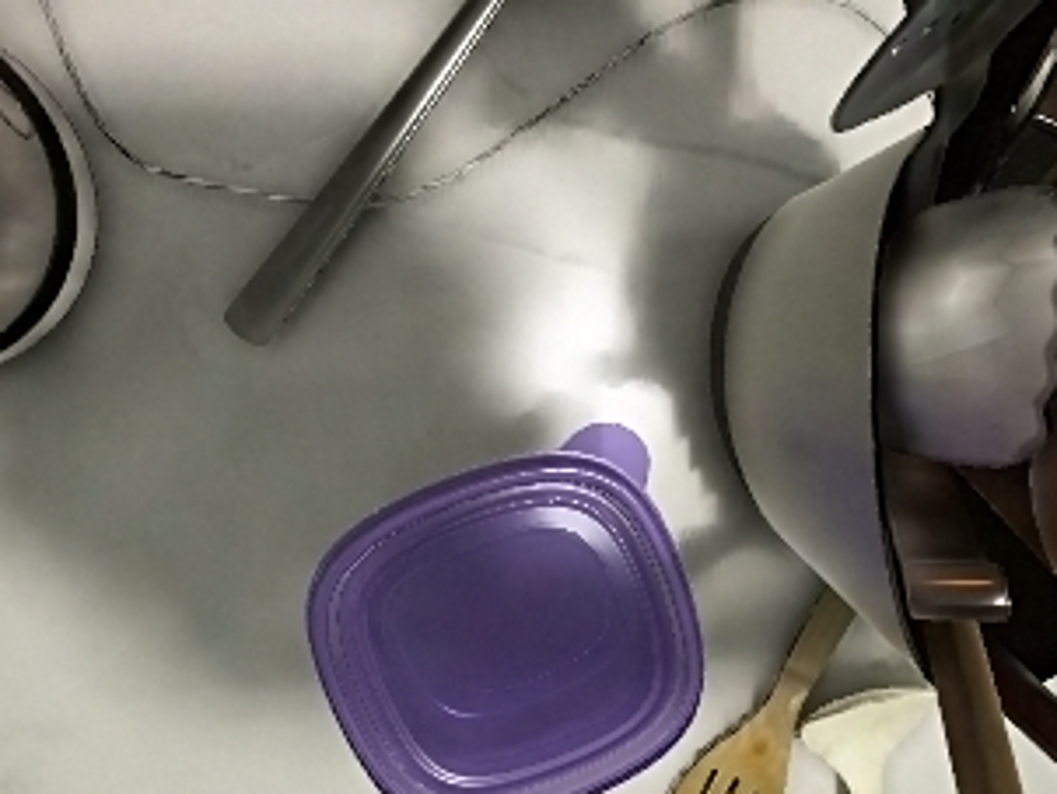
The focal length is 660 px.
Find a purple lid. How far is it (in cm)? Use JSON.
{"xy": [526, 645], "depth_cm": 30.5}
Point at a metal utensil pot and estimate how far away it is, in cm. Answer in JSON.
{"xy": [782, 302], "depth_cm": 25.3}
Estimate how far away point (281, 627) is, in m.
0.345
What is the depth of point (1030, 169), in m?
0.225
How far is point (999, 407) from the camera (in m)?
0.145
